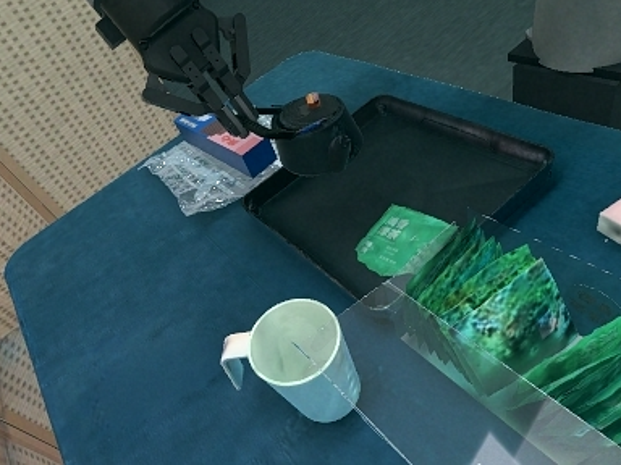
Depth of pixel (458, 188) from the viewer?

I'd say 57.9 cm.

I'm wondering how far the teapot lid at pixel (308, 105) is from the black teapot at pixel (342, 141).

Roughly 6.5 cm in a straight line.

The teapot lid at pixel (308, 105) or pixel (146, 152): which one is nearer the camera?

I'd say the teapot lid at pixel (308, 105).

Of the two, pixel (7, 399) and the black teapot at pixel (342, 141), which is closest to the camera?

Going with the black teapot at pixel (342, 141).

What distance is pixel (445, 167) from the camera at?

It's roughly 60.9 cm from the lens.

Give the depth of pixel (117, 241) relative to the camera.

71.0 cm or so.

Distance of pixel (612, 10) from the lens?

Around 60.3 cm.

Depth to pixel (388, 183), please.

62.2 cm from the camera.

